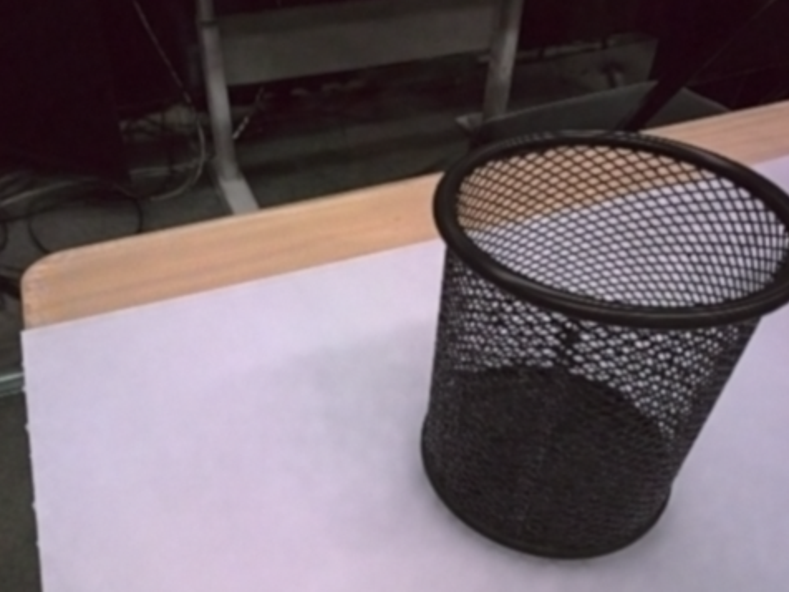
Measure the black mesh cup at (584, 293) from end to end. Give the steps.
Real span ≈ 12.9 cm
Edge pixels: (447, 508), (681, 142)
Span in pixels = √((681 − 447)² + (508 − 142)²) = 434 px
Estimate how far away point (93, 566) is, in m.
0.205
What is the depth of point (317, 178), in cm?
171.5
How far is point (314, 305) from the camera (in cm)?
30.1
